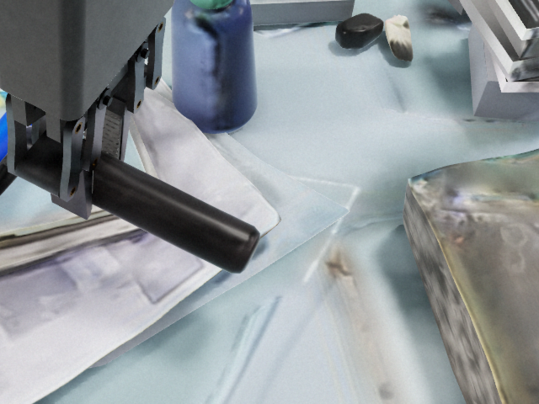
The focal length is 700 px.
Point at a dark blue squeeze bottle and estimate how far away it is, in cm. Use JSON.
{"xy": [206, 37], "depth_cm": 44.6}
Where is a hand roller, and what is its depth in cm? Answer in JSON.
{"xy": [234, 247], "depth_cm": 37.8}
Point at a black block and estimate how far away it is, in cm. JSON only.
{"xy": [369, 26], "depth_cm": 54.9}
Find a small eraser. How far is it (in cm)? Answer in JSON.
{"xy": [393, 34], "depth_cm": 55.1}
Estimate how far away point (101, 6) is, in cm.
25.2
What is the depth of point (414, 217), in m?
0.428
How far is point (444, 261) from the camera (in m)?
0.394
